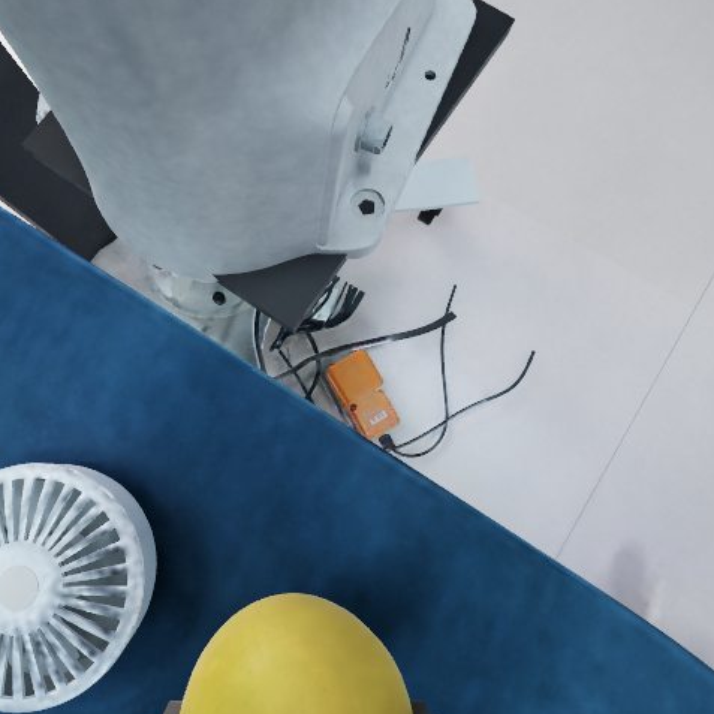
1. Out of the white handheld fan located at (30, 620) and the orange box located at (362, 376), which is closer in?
the white handheld fan
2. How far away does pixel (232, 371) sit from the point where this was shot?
roughly 20.3cm
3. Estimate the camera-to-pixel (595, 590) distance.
roughly 20.7cm
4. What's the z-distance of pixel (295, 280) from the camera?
roughly 20.7cm
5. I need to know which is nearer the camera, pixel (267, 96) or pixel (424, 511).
pixel (267, 96)
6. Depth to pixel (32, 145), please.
roughly 20.3cm
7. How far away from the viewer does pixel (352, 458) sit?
roughly 20.3cm
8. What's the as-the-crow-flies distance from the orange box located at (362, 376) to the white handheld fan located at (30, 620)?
roughly 74.1cm
